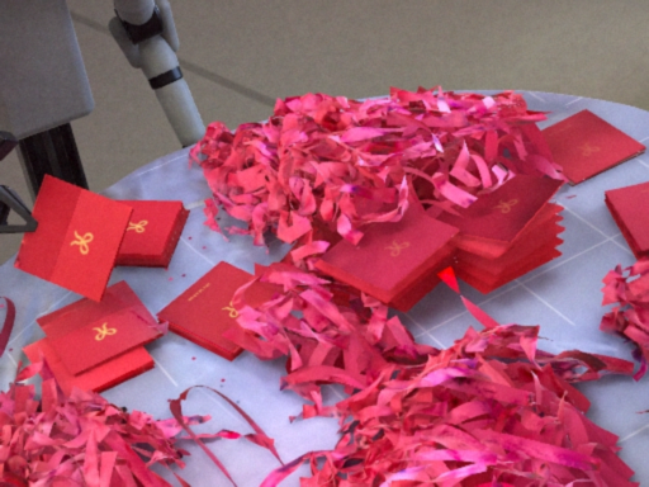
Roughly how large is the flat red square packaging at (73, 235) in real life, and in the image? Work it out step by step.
Physical size ≈ 13.8 cm
Opposite edges: (57, 284), (89, 191)
Apparent size = sqrt((89 - 57)^2 + (284 - 191)^2) = 98 px
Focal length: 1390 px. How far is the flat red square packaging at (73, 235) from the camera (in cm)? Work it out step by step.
Distance from the camera = focal length * physical size / apparent size = 1390 * 13.8 / 98 = 195.7 cm
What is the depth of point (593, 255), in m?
1.968
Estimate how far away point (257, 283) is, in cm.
198.0
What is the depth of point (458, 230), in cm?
185.9
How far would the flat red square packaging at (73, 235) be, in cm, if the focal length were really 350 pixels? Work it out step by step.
Distance from the camera = focal length * physical size / apparent size = 350 * 13.8 / 98 = 49.3 cm
